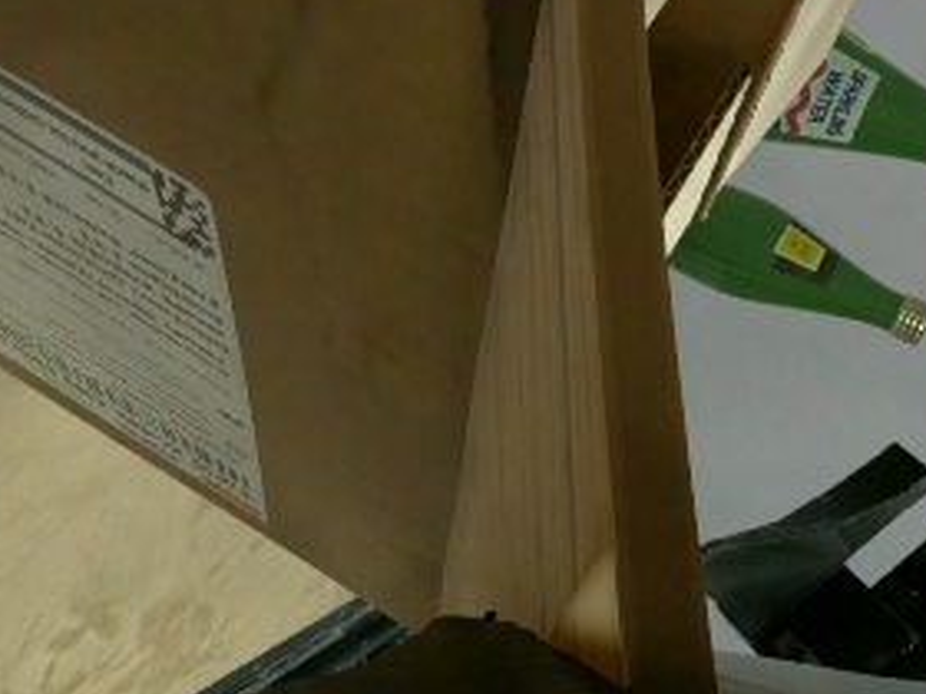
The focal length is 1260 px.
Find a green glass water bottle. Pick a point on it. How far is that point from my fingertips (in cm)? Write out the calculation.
Where the fingertips would meet: at (513, 591), depth ≈ 8.2 cm
Green glass water bottle: at (768, 259), depth ≈ 77.4 cm
Ahead = object depth − fingertip depth = 77.4 − 8.2 = 69.2 cm
Right of the fingertips ≈ 22.2 cm
Down from the fingertips ≈ -4.4 cm
Total distance = √(ahead² + right² + down²) = √(69.2² + 22.2² + (-4.4)²) = 72.8 cm
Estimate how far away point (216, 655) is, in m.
0.530
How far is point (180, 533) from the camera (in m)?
0.446
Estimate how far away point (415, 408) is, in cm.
12.7
